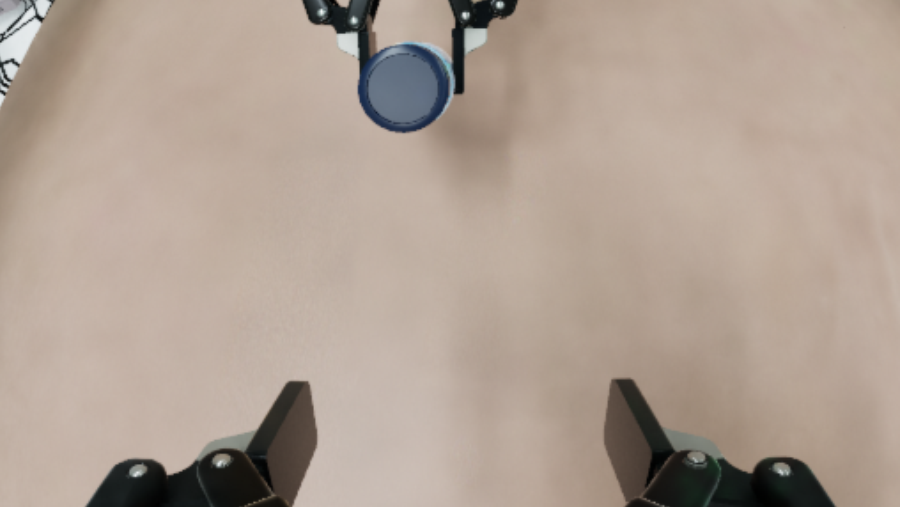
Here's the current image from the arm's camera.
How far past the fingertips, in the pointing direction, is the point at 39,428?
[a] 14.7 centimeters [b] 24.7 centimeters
a
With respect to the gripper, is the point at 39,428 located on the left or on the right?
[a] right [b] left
b
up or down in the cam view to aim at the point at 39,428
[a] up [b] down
b
